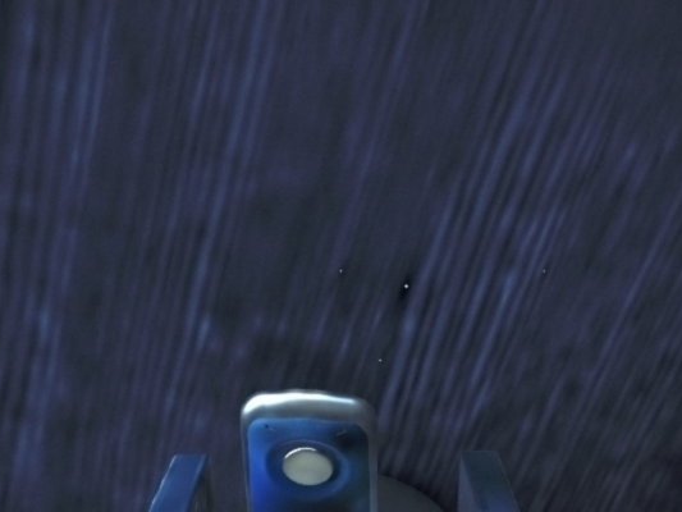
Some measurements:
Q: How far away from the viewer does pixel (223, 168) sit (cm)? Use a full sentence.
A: Along the camera's viewing axis, pixel (223, 168) is 14.3 centimeters out.
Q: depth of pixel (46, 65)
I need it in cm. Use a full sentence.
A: The distance from the camera to pixel (46, 65) is 13.5 centimeters.
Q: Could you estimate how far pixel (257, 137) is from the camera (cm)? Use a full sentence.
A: From where the picture was taken, pixel (257, 137) is about 14.0 centimeters away.
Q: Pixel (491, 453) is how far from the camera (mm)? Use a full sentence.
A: The range from the camera to pixel (491, 453) is 116 millimeters.
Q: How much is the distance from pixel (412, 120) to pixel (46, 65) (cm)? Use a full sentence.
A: Taking depth into account, pixel (412, 120) and pixel (46, 65) are 8.6 centimeters apart.
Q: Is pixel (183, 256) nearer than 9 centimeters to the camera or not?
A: Nope
